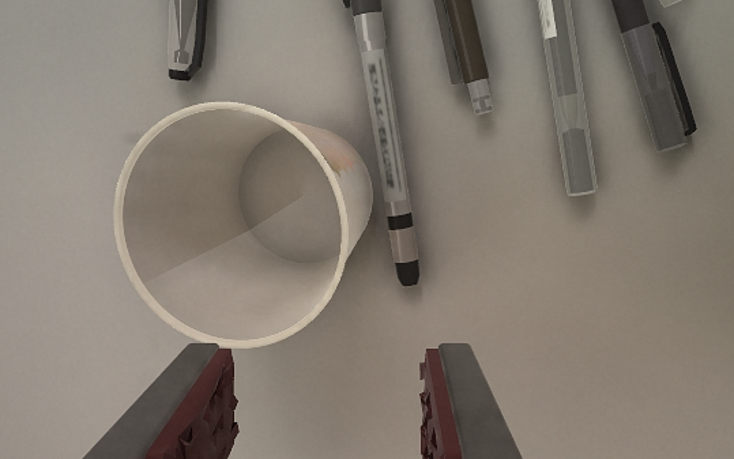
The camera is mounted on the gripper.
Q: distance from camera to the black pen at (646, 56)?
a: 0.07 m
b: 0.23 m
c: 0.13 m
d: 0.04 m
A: b: 0.23 m
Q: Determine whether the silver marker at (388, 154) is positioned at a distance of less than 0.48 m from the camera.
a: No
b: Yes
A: b: Yes
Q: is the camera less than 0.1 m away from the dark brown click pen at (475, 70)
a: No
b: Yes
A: a: No
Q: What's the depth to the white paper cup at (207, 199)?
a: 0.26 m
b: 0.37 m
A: a: 0.26 m
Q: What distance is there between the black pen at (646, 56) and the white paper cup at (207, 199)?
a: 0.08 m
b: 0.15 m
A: b: 0.15 m
